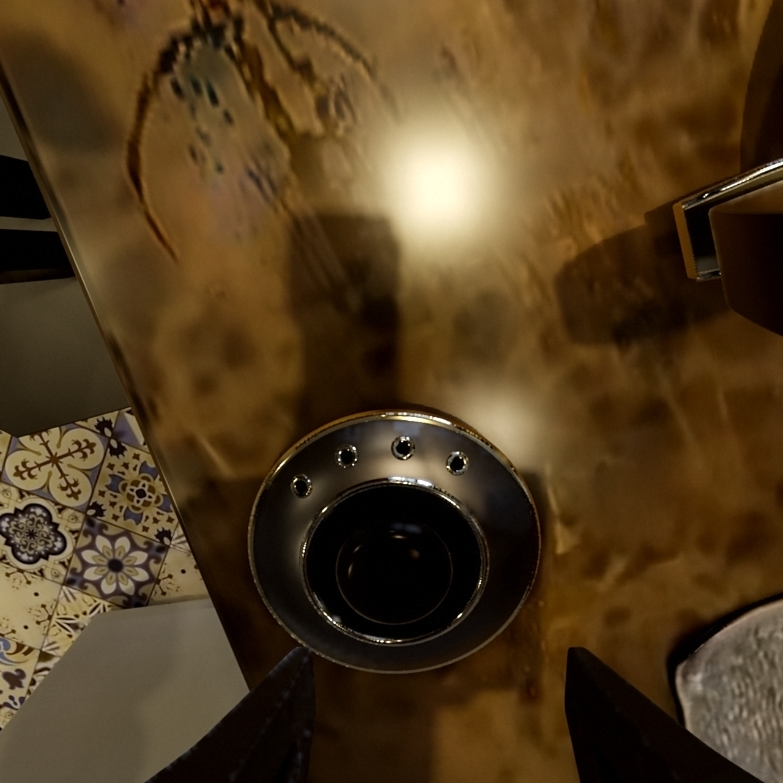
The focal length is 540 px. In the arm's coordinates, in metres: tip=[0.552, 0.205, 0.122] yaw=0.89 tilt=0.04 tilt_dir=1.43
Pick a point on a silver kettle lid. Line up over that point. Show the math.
Silver kettle lid: at (436, 509)
Where the gripper would land: (427, 572)
Error right in the image ≈ 0.004 m
Error up in the image ≈ 0.010 m
Image right, in the arm's axes = (cos(yaw), sin(yaw)) = (cos(0.89), sin(0.89)) = (0.629, 0.777)
Image up, in the arm's axes = (-sin(yaw), cos(yaw)) = (-0.777, 0.629)
Move = error right · image right + error up · image up = 0.004 · (0.629, 0.777) + 0.010 · (-0.777, 0.629) = (-0.005, 0.009) m
Target = tip + move = (0.552, 0.205) + (-0.005, 0.009) = (0.547, 0.214) m
Distance to move = √((-0.005)² + 0.009²) = 0.010 m
Already lined up (within 0.02 m)? 0.010 < 0.02, so yes
